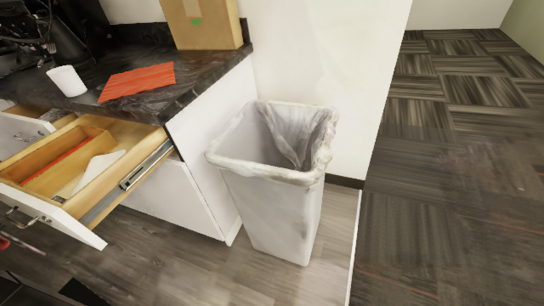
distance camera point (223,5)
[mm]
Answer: 836 mm or so.
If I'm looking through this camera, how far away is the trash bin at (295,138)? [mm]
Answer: About 896 mm from the camera.
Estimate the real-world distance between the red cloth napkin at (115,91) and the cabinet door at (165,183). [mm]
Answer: Straight line: 377 mm.
